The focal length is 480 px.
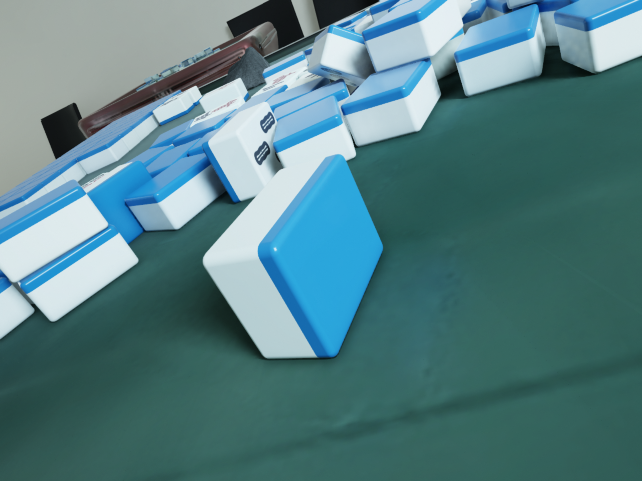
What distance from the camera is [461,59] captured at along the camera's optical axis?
0.721 ft

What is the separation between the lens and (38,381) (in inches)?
6.71

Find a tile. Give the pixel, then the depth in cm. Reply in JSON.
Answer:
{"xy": [314, 237], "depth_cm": 11.3}

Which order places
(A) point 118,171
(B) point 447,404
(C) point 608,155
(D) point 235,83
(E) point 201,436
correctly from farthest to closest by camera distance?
(D) point 235,83, (A) point 118,171, (C) point 608,155, (E) point 201,436, (B) point 447,404

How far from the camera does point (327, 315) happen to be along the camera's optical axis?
0.113m

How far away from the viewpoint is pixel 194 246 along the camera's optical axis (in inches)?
8.54

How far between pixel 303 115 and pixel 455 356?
0.171 m

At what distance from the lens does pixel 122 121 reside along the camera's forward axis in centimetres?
73.5

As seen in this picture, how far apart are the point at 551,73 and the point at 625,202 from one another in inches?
4.54

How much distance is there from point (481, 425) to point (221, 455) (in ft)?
0.181

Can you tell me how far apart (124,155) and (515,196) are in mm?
523

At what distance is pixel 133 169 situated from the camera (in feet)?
0.875

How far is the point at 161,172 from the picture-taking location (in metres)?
0.274

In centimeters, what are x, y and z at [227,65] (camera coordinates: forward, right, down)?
(206.2, -39.9, -75.2)

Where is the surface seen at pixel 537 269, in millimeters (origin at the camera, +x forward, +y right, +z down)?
(111, 50, 7)

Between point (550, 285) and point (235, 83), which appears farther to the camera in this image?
point (235, 83)

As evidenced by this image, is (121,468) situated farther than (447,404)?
Yes

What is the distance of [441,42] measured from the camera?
9.23 inches
